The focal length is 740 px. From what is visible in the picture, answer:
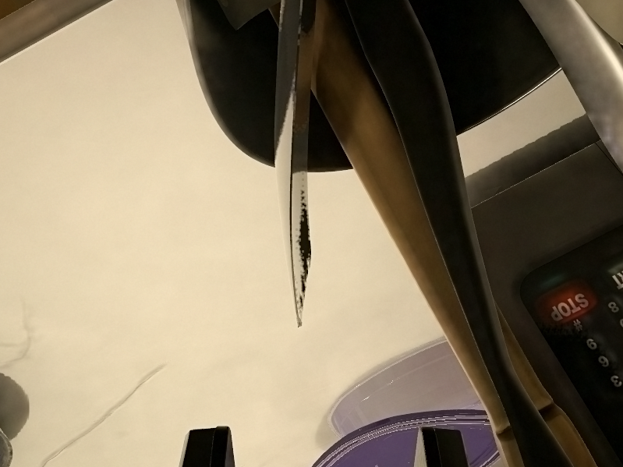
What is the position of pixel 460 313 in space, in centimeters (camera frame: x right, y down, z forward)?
(4.1, 2.2, 20.3)

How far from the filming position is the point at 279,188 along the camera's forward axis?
0.511 ft

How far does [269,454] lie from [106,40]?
1.472 feet

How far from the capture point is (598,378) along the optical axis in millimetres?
365

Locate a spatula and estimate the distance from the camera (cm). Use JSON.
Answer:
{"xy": [295, 39], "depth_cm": 13.7}

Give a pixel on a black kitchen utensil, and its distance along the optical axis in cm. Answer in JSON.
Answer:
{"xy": [436, 145], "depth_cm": 19.2}

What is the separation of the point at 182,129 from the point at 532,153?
0.226m

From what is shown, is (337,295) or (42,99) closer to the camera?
(42,99)

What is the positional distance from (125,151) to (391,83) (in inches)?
7.74

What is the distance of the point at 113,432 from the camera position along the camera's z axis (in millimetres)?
548

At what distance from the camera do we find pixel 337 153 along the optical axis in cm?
22.5

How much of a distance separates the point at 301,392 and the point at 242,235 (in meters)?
0.208

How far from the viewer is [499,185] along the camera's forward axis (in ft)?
1.567

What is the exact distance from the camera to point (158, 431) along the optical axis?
569 mm

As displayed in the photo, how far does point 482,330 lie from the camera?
0.180m

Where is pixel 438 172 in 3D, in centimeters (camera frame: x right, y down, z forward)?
(3.3, -1.6, 19.1)

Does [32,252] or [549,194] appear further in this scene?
[549,194]

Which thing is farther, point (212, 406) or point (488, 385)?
point (212, 406)

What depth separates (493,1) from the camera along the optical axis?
215 millimetres
